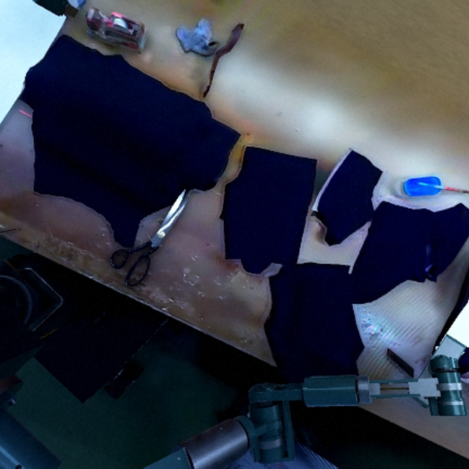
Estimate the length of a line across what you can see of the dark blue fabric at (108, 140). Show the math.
Actual size ≈ 49.5 cm
Opposite edges: (24, 88), (189, 191)
Size in pixels = √((189 − 24)² + (191 − 88)²) = 195 px
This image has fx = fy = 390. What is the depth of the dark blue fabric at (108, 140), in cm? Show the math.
Distance from the camera = focal length × actual size / size in pixels = 390 × 49.5 / 195 = 99.0 cm
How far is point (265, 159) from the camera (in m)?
1.075
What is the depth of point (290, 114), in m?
1.098
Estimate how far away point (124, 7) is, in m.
1.063
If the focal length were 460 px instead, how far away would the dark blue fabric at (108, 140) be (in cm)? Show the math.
Distance from the camera = focal length × actual size / size in pixels = 460 × 49.5 / 195 = 116.8 cm
